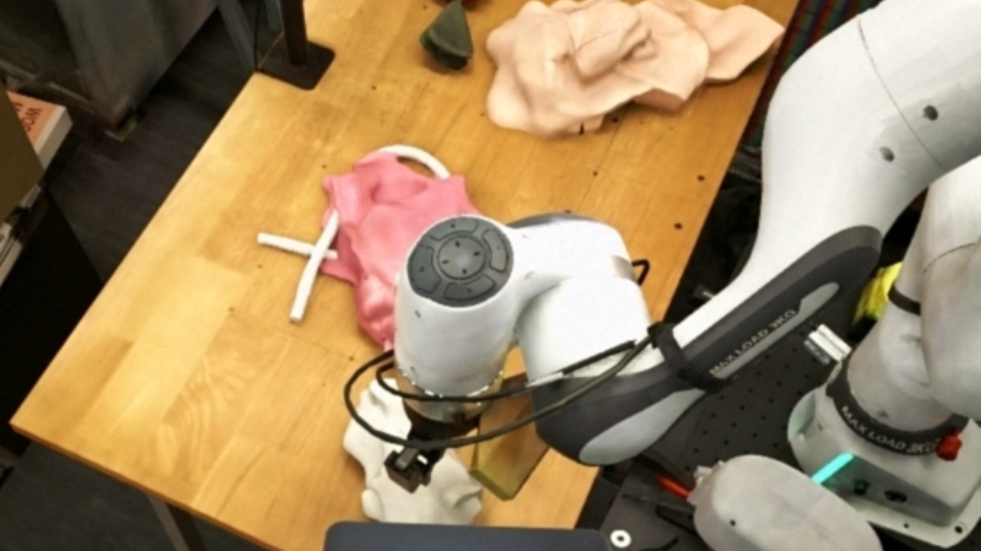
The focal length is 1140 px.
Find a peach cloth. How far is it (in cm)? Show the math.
Pixel: (643, 47)
Endpoints: (494, 77), (784, 30)
Size in pixels = sqrt((784 - 494)^2 + (77 - 30)^2) = 294 px
True size: about 37.2 cm
Distance from the camera = focal length * true size / size in pixels = 1140 * 37.2 / 294 = 144.2 cm
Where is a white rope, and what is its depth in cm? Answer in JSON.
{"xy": [330, 235], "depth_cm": 130.7}
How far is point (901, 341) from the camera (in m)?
1.057
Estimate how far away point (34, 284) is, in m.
2.021
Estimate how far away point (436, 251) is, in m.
0.759
